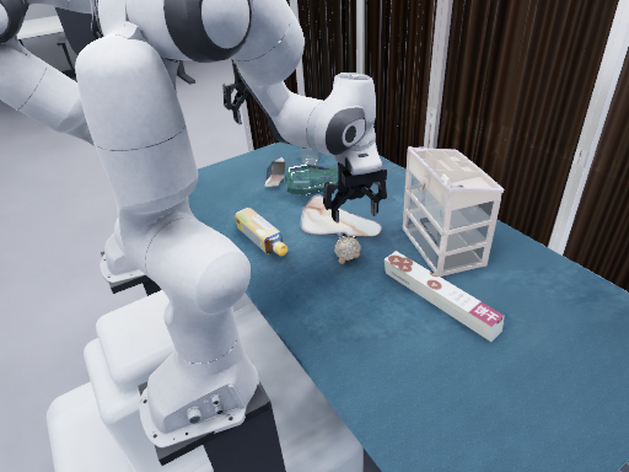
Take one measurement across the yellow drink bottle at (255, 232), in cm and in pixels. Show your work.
Physical size ~ 6.9 cm
Edges: (250, 239), (266, 220)
Size in the image = sqrt((266 - 250)**2 + (239 - 220)**2) = 25 px
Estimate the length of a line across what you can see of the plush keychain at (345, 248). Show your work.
Physical size ~ 6.3 cm
Edges: (336, 253), (358, 243)
Size in the image = sqrt((358 - 336)**2 + (253 - 243)**2) = 24 px
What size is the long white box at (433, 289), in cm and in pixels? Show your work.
Physical size ~ 30.3 cm
Edges: (384, 260), (502, 331)
Size in the image = sqrt((502 - 384)**2 + (331 - 260)**2) = 138 px
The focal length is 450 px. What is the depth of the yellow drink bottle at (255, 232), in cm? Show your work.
Depth = focal length * physical size / size in the image = 450 * 6.9 / 25 = 124.2 cm
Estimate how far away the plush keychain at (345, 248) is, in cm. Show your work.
Depth = focal length * physical size / size in the image = 450 * 6.3 / 24 = 118.1 cm
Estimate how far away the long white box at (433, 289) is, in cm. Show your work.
Depth = focal length * physical size / size in the image = 450 * 30.3 / 138 = 98.8 cm
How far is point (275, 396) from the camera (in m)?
1.262
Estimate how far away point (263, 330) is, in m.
1.463
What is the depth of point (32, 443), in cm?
159.5
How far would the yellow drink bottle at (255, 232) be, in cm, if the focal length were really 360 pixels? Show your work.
Depth = focal length * physical size / size in the image = 360 * 6.9 / 25 = 99.4 cm
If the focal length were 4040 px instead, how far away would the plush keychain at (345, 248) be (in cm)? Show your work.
Depth = focal length * physical size / size in the image = 4040 * 6.3 / 24 = 1060.5 cm
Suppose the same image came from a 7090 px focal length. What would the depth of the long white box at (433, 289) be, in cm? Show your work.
Depth = focal length * physical size / size in the image = 7090 * 30.3 / 138 = 1556.7 cm
